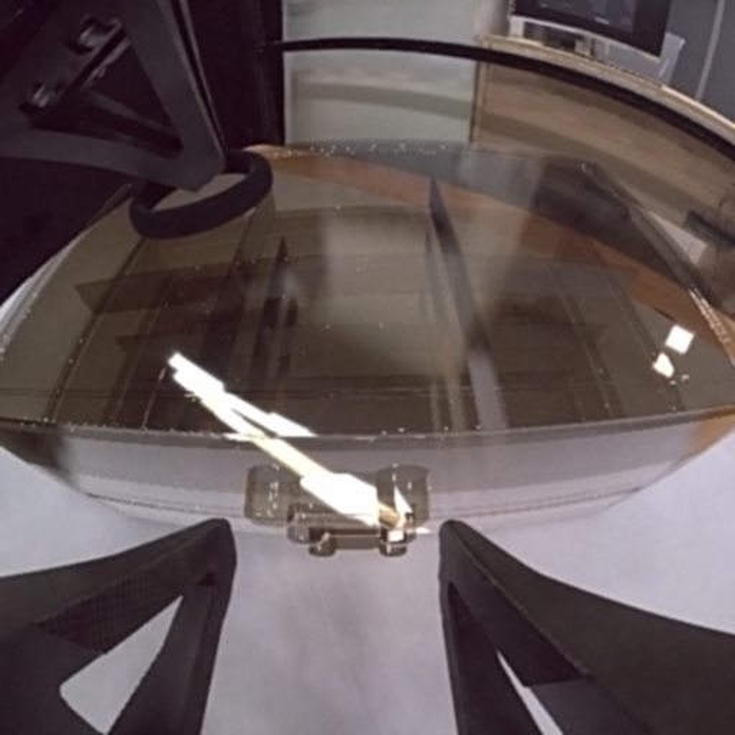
Less than 14 centimetres between the lens and the black ring seen at (x=230, y=201)?
Answer:
yes
At what distance from the camera does the surface at (x=574, y=569) appear?
Answer:
12.4 centimetres
I'm trying to tell which is farther from the camera, the surface at (x=467, y=544) or the surface at (x=85, y=526).
Answer:
the surface at (x=85, y=526)
